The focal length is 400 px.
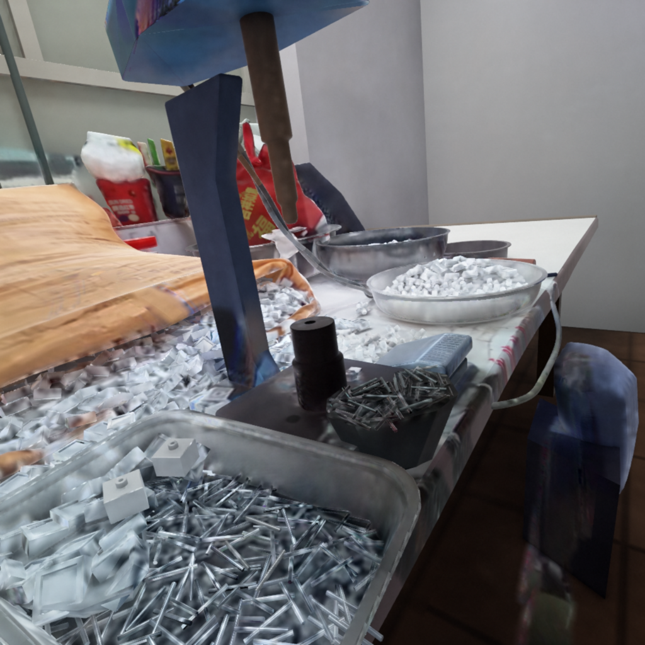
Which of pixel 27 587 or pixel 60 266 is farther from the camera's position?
pixel 60 266

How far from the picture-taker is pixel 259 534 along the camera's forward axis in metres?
0.20

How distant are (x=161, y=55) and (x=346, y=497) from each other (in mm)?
294

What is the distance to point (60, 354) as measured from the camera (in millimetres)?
375

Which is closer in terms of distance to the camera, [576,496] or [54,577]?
[54,577]

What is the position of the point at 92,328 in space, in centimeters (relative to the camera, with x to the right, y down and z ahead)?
(-24.0, 0.6, 41.5)

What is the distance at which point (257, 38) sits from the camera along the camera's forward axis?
0.23 m

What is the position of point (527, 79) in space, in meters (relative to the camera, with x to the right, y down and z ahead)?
(0.981, -1.162, 1.906)

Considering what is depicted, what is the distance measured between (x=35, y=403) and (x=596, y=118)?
2307 millimetres

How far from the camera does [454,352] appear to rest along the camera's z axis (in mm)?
340

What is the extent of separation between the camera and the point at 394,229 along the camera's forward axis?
36.68 inches

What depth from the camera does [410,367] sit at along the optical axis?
337 millimetres

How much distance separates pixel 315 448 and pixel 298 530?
0.04m

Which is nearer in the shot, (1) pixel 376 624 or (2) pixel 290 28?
(1) pixel 376 624

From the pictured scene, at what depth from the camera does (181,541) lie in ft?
0.68

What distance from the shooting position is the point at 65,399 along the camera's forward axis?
34.1cm

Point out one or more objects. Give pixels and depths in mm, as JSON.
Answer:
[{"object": "red pack", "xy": [130, 189], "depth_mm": 1017}, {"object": "dark blue box", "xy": [580, 491], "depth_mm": 781}]

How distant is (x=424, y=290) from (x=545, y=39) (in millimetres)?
1931
